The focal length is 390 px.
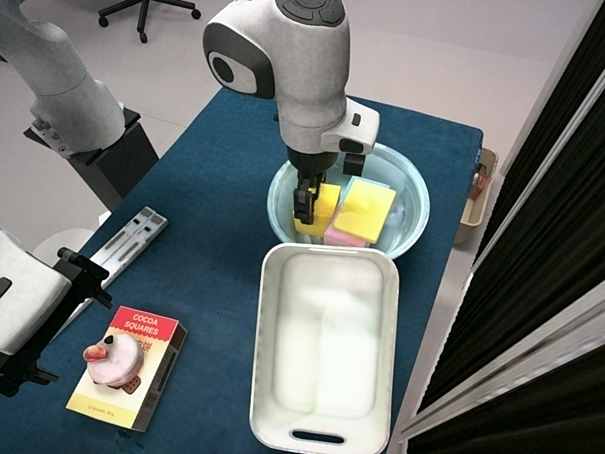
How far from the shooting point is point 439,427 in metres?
0.738

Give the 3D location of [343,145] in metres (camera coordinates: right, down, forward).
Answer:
(0.052, -0.103, 0.494)

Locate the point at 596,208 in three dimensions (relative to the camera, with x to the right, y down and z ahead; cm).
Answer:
(32.7, -2.0, 43.2)

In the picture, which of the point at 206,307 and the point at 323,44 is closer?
the point at 323,44

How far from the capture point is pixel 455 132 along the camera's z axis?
821 mm

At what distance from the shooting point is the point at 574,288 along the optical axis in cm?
39.2

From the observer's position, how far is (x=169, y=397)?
571 mm

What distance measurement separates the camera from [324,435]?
1.747 feet

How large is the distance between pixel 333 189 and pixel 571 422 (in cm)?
44.9

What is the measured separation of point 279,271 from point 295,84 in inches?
9.90

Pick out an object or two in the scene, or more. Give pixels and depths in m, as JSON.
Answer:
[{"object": "white plastic bin", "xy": [323, 358], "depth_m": 0.551}, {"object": "long white slab", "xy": [133, 233], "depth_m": 0.713}, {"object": "toy cake", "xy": [121, 354], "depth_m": 0.526}, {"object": "snack box", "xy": [130, 397], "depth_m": 0.528}, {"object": "yellow block", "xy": [373, 205], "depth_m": 0.633}]

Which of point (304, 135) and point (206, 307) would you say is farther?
point (206, 307)

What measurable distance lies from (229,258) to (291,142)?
27.4 cm

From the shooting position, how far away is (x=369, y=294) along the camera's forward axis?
1.807ft

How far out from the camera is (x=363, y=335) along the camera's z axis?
54.7 centimetres

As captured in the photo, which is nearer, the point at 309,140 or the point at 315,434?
the point at 309,140

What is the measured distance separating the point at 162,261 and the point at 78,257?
0.978 feet

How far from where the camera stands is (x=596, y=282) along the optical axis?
0.349 m
